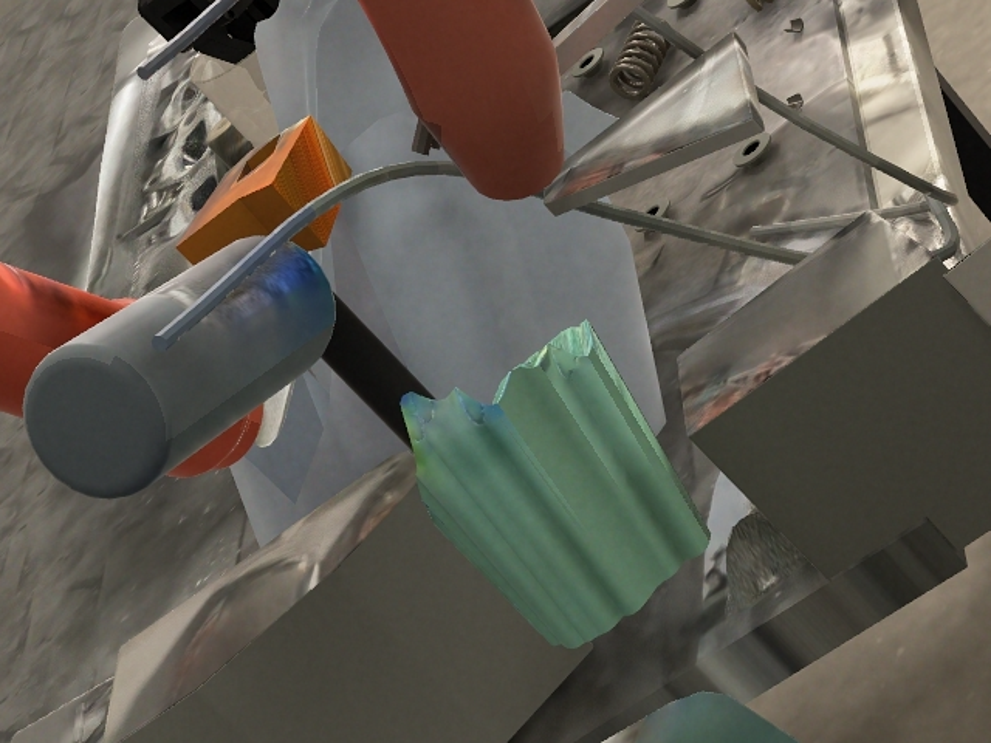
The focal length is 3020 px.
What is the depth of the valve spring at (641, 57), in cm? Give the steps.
Real span ~ 4.3 cm
Endpoints: (621, 97), (653, 34)
Span in the image = sqrt((653 - 621)**2 + (97 - 34)**2) = 71 px
Depth = focal length * real span / span in the image = 3020 * 4.3 / 71 = 182.9 cm
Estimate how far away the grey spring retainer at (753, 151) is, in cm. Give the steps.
Real span ~ 2.5 cm
Endpoints: (738, 167), (770, 134)
Span in the image = sqrt((770 - 738)**2 + (167 - 134)**2) = 46 px
Depth = focal length * real span / span in the image = 3020 * 2.5 / 46 = 164.1 cm
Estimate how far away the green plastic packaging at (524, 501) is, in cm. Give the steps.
Real span ~ 8.9 cm
Endpoints: (453, 543), (651, 429)
Span in the image = sqrt((651 - 453)**2 + (543 - 429)**2) = 228 px
Depth = focal length * real span / span in the image = 3020 * 8.9 / 228 = 117.9 cm
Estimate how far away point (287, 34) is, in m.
1.35
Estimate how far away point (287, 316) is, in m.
1.21
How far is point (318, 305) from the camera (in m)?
1.24
